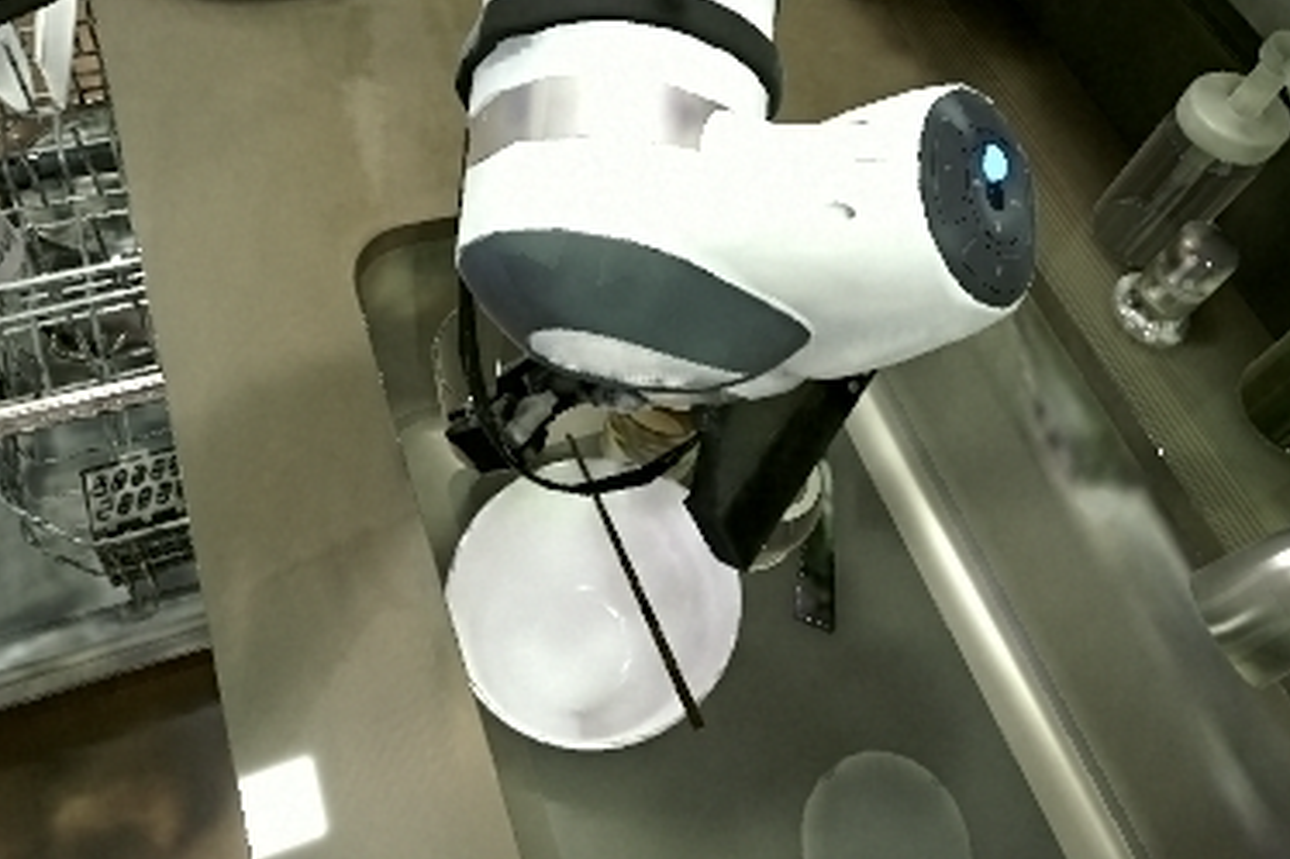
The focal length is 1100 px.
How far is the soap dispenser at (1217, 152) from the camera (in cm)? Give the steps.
Real size: about 5.9 cm
Edges: (1169, 113), (1251, 181)
Size in the image = sqrt((1251 - 1169)^2 + (181 - 113)^2) = 107 px
Depth = focal length * real size / size in the image = 1100 * 5.9 / 107 = 60.7 cm
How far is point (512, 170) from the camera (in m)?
0.307
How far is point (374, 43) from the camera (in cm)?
65.9
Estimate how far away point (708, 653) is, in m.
0.646
